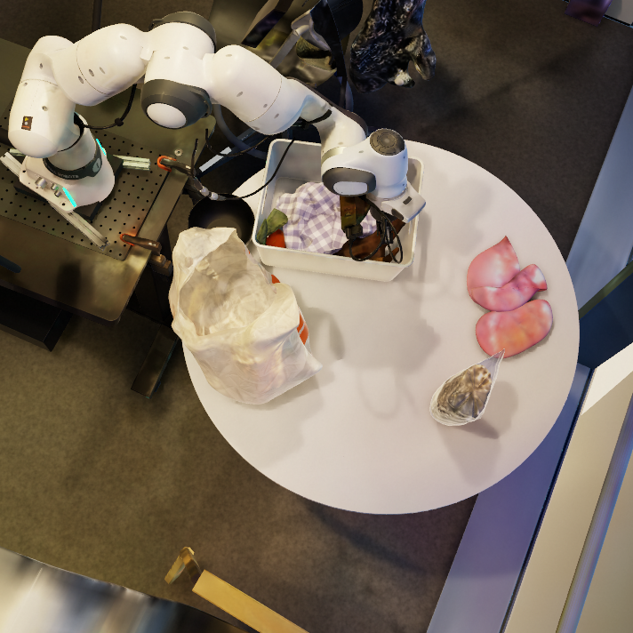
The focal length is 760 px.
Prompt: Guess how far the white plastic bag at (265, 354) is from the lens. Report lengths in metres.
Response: 1.61

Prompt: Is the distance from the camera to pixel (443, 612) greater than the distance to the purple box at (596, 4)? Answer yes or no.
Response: no

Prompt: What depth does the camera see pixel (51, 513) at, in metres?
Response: 2.42

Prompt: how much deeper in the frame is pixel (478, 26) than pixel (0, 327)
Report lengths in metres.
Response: 0.69

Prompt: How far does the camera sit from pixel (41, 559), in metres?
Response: 2.37

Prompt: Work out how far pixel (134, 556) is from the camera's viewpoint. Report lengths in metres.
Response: 2.39

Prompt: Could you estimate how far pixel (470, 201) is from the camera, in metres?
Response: 2.02

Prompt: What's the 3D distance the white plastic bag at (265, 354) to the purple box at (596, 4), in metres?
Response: 2.35

